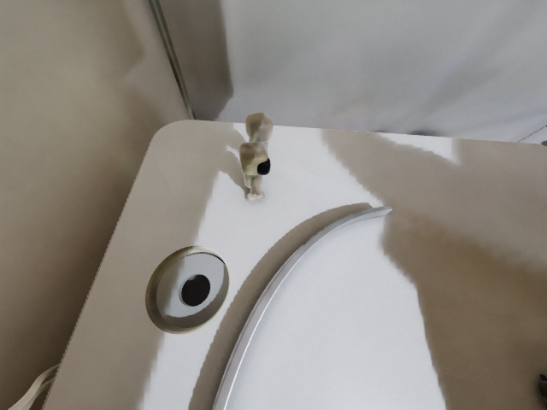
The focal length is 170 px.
Distance of the desk toy at column 259, row 161 relative to the point at column 318, row 21?
about 34.1 centimetres
If I'm looking through this camera, how far away is the point at column 318, row 21?
about 29.7 centimetres
Estimate the distance between the camera and the desk toy at column 259, row 161.
about 14.0 centimetres
distance from the point at column 14, row 125 to the point at column 314, row 120?
about 49.5 centimetres
From the camera's viewpoint, is the point at column 14, row 125 closer in than the point at column 314, row 120? (Y/N)
Y
What's farther from the viewpoint: the point at column 198, row 391 or the point at column 204, row 110?
the point at column 204, row 110
